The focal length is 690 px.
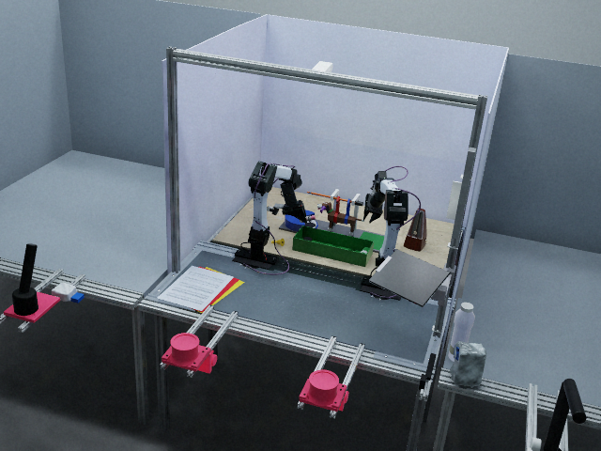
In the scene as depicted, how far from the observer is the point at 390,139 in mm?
3621

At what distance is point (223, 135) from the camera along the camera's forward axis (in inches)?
132.40

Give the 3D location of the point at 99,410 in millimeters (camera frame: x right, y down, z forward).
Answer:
(-978, 896, 3368)

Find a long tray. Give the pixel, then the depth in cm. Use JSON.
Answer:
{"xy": [333, 249], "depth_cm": 325.7}

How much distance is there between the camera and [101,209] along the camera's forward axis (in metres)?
3.58

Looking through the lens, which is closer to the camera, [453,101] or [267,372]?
[453,101]

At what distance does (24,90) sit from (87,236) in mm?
1017

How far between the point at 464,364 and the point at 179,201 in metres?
1.39

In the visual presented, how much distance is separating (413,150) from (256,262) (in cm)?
105.1

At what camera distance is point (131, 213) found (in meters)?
3.56

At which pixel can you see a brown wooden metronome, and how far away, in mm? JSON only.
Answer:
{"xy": [410, 243], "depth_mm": 3411}

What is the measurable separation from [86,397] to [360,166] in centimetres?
183.5

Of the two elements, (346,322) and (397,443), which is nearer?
(346,322)

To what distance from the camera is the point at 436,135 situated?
3531 mm

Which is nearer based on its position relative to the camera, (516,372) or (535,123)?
(516,372)

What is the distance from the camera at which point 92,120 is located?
416.2 cm

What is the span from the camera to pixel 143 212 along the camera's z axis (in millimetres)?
3581

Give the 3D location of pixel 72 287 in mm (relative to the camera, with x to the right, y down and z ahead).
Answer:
(-939, 257, 2860)

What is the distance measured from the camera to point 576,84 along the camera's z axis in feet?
10.58
